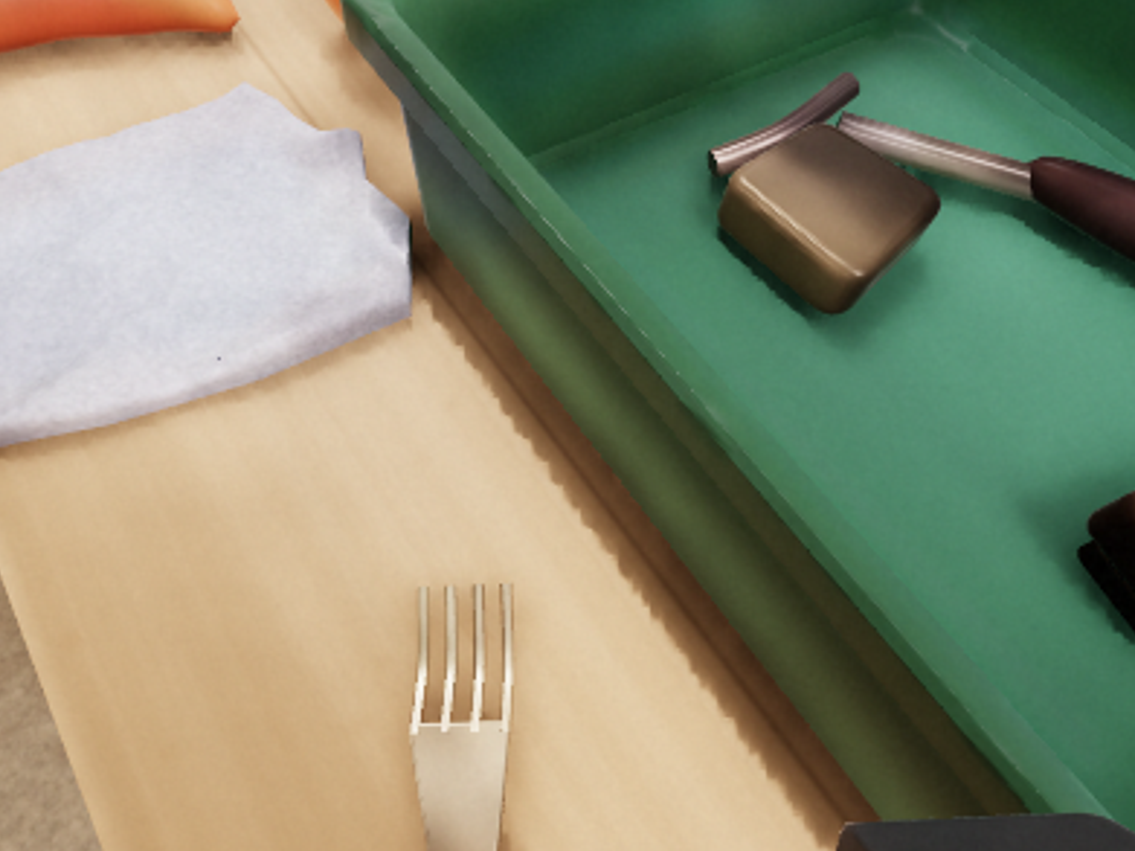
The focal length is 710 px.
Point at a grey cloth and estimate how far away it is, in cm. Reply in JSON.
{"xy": [155, 288], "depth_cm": 21.1}
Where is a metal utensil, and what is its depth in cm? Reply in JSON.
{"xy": [477, 779], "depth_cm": 15.8}
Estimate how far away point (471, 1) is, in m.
0.21
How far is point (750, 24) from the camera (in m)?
0.26
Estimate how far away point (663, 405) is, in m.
0.15
